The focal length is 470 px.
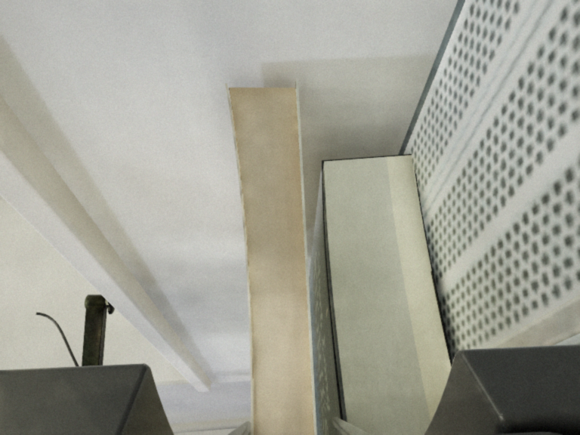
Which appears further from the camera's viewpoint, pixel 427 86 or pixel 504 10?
pixel 427 86

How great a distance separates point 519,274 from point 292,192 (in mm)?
76

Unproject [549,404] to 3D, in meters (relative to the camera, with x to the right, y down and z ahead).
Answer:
(0.024, 0.017, 0.043)

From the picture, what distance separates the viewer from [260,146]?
17.4 centimetres

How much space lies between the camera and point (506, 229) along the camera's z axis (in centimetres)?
14.1

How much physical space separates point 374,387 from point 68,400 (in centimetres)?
14.9

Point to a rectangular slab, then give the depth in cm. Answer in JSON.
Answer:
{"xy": [277, 349], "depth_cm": 14.1}

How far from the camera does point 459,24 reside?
0.166m

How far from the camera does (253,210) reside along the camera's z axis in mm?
162

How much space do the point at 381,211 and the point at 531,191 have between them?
88 millimetres

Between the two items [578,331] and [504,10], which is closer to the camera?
[578,331]

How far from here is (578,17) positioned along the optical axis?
0.105 meters

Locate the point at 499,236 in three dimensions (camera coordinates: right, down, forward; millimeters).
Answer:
(64, 6, 145)

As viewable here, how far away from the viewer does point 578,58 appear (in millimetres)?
106

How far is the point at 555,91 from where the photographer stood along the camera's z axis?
11.5 centimetres

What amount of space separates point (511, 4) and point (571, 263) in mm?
73

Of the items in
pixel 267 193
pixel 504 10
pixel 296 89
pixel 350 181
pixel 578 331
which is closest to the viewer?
pixel 578 331

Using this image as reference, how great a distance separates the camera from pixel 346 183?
0.714 ft
